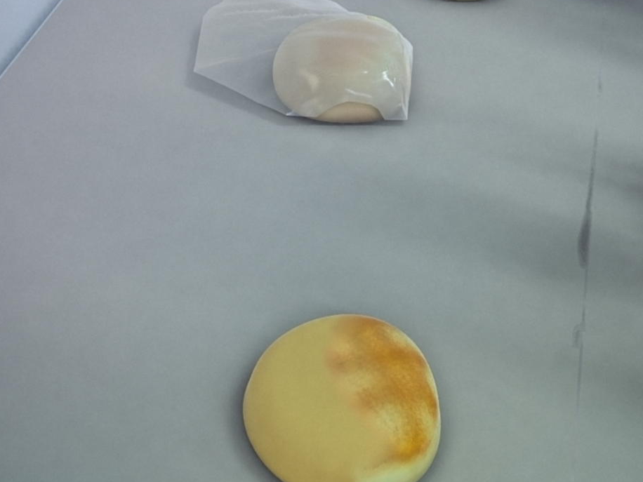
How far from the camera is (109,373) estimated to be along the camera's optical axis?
0.534m

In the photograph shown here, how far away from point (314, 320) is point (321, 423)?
65mm

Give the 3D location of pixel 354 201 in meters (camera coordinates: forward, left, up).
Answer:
(0.637, -0.019, 0.024)

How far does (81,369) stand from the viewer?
0.534 meters

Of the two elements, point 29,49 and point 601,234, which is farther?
point 29,49

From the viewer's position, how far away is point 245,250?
0.602 metres

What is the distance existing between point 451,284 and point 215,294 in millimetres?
130

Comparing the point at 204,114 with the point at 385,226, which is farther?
the point at 204,114

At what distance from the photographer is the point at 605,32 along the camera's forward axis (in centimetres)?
78.6

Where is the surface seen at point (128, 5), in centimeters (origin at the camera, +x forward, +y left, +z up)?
(77.1, 13.9, 16.9)

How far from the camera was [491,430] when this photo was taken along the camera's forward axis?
0.523 metres

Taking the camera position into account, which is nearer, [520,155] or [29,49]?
[520,155]

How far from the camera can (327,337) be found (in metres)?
0.512

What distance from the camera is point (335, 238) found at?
61.3 cm

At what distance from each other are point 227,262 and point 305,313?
57 millimetres

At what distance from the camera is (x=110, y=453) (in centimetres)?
50.0

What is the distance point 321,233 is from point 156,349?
4.87 inches
